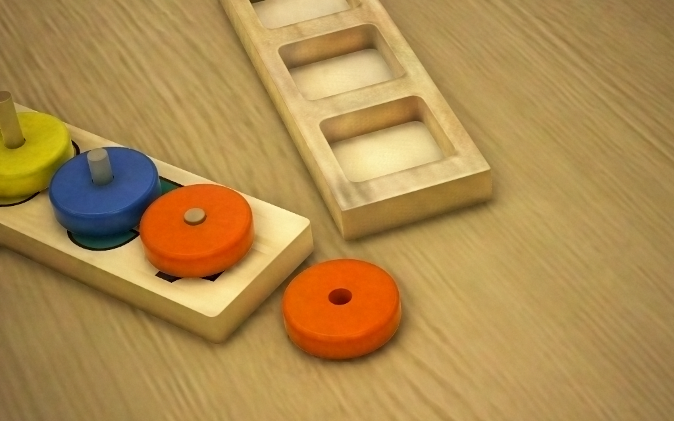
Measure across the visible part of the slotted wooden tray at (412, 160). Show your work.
True span ≈ 5.6 cm
Edge pixels: (289, 134), (422, 65)
Apparent span = sqrt((422 - 289)^2 + (134 - 65)^2) = 150 px
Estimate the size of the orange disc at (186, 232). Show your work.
True span ≈ 3.7 cm
Edge pixels: (141, 243), (253, 218)
Apparent span = sqrt((253 - 141)^2 + (243 - 218)^2) = 115 px
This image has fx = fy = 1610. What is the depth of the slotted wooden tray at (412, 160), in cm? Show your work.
Distance from the camera = focal length * true span / apparent span = 1610 * 5.6 / 150 = 60.1 cm
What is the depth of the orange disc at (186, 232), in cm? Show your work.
Distance from the camera = focal length * true span / apparent span = 1610 * 3.7 / 115 = 51.8 cm
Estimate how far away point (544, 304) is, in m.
0.513
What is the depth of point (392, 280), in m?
0.513
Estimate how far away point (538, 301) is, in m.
0.514
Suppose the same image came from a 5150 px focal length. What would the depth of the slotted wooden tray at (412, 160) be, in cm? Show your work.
Distance from the camera = focal length * true span / apparent span = 5150 * 5.6 / 150 = 192.3 cm
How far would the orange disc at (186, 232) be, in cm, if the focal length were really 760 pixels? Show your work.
Distance from the camera = focal length * true span / apparent span = 760 * 3.7 / 115 = 24.5 cm
